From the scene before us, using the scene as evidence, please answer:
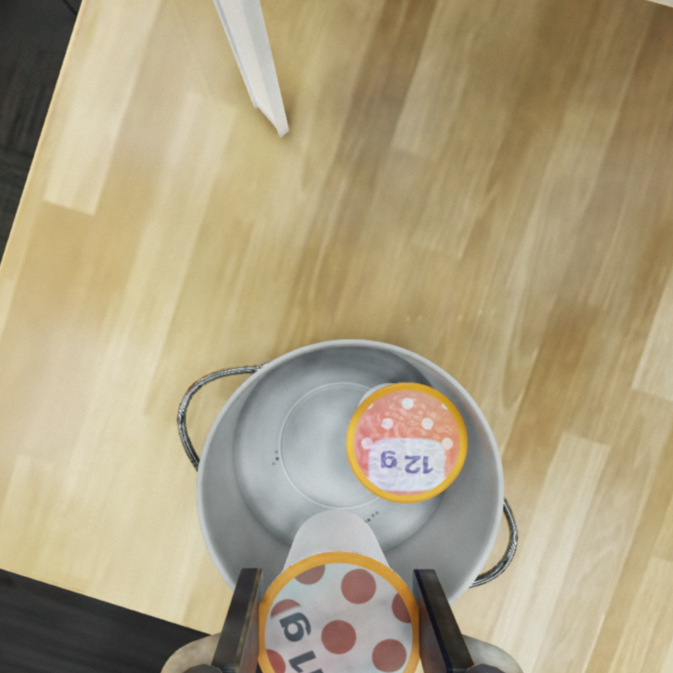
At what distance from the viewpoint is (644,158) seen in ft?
0.709

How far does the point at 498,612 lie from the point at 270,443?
0.154 meters

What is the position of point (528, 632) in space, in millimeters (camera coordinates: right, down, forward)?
(103, 160, 232)

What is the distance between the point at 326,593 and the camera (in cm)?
12.5

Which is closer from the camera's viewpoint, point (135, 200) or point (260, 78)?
point (260, 78)

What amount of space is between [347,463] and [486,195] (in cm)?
15.9

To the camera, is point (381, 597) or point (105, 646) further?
point (105, 646)

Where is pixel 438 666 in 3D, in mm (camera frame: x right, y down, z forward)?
(25, 81, 105)

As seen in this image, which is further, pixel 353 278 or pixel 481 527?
pixel 353 278

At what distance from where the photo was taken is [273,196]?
20.9cm

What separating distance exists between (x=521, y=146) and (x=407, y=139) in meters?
0.060

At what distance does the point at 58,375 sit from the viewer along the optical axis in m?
0.211

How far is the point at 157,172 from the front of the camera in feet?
0.674

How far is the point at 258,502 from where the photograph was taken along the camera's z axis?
21.5cm

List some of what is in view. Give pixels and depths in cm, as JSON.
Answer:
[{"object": "coffee pod", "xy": [367, 619], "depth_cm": 12.7}]

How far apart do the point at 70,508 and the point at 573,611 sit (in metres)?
0.275

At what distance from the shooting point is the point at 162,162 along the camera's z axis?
0.673 ft

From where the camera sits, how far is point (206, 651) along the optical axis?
0.105 metres
